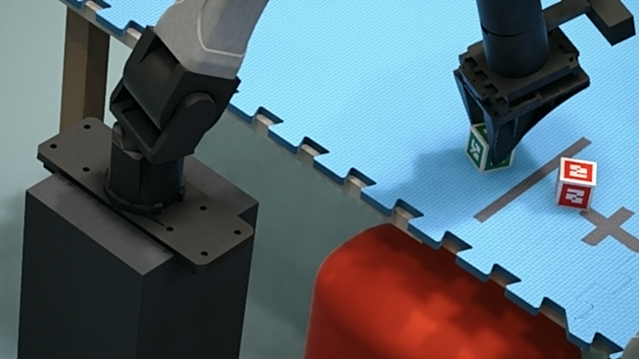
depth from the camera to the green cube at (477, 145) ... 7.8ft.
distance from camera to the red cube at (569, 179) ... 7.7ft.
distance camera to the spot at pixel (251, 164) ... 10.2ft.
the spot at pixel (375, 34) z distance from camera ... 8.3ft.
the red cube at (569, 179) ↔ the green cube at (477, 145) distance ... 0.3ft.
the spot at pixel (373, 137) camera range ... 7.9ft.
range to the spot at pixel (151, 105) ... 6.9ft.
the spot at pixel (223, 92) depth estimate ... 6.9ft.
